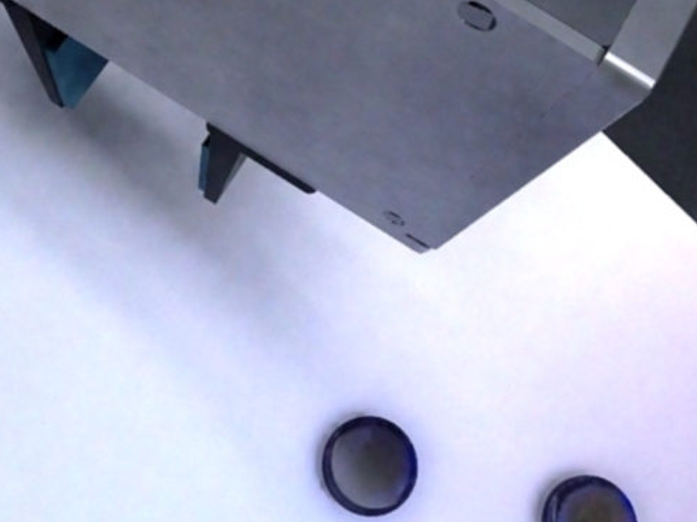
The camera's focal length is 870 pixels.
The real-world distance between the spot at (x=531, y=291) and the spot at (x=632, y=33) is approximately 0.237 meters.
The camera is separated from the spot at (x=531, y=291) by 0.322 meters.
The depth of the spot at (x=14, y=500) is 0.274 meters.
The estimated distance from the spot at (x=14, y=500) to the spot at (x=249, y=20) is 0.212 meters.
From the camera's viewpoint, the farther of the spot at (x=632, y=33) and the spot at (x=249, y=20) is the spot at (x=249, y=20).
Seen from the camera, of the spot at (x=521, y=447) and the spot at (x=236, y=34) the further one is the spot at (x=521, y=447).
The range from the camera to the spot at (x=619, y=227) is 0.334 meters.
